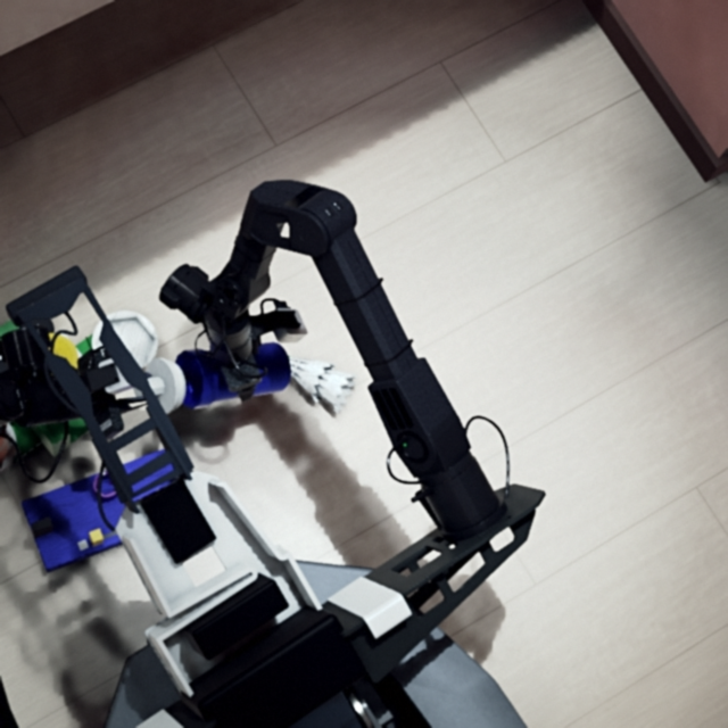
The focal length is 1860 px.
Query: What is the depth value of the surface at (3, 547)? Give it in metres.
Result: 2.67 meters
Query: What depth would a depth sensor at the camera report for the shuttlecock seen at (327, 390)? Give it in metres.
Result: 2.75 meters
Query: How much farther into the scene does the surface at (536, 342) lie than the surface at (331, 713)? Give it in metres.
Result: 0.61 meters
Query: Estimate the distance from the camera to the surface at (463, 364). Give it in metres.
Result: 2.84 meters
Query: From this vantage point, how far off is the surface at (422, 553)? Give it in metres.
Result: 2.39 meters
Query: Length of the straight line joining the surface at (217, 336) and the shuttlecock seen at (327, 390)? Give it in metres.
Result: 0.34 meters
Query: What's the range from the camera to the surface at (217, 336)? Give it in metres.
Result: 2.44 meters
